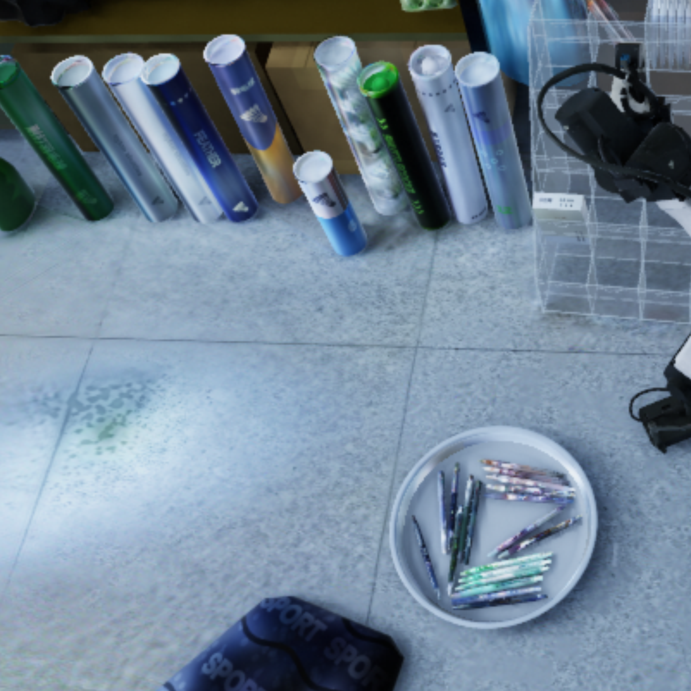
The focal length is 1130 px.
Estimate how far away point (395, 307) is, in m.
1.999
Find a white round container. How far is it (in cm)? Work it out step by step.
Pixel: (519, 445)
Endpoints: (389, 527), (597, 527)
Size in pixels = 597 - 389 = 208 px
True size ≈ 32.0 cm
Distance from the camera = focal length · true size / size in pixels = 1130 · 32.0 / 208 = 173.8 cm
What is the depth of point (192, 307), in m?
2.066
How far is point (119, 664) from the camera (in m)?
1.719
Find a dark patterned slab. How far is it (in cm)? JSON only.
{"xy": [323, 681], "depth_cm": 159.9}
